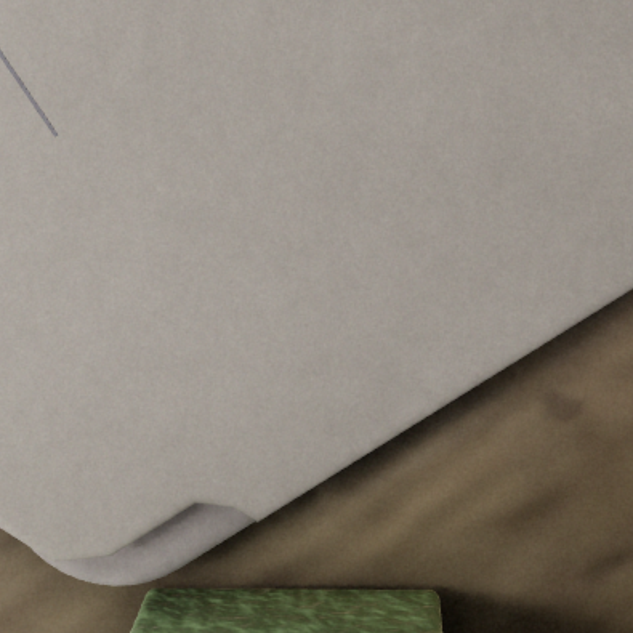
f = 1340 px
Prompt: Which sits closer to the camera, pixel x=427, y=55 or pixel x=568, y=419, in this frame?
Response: pixel x=427, y=55

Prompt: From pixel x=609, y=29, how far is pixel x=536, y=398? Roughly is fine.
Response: 4 cm

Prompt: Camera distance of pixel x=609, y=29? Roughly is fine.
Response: 13 cm

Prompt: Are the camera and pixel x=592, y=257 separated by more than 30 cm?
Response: no

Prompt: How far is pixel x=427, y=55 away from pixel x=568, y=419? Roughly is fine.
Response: 5 cm

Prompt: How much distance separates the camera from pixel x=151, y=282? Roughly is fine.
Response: 14 cm

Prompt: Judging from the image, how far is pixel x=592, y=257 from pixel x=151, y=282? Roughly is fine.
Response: 4 cm

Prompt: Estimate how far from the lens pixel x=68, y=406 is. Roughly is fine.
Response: 14 cm

